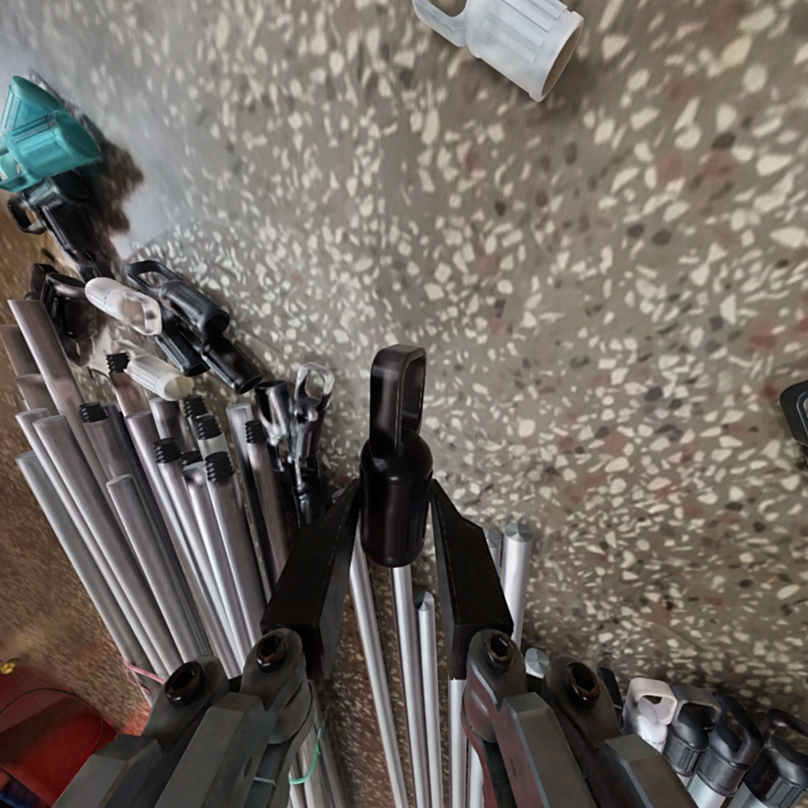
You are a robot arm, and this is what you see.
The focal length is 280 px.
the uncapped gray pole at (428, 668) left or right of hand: right
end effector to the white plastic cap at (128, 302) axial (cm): 14.5
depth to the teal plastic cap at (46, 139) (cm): 20.9
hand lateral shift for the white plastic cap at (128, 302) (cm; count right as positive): -21.9
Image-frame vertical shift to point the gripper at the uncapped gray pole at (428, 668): down
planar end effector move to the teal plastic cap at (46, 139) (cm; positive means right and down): -26.1, -17.8
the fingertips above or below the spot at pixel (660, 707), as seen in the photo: above
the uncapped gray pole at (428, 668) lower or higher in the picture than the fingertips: lower
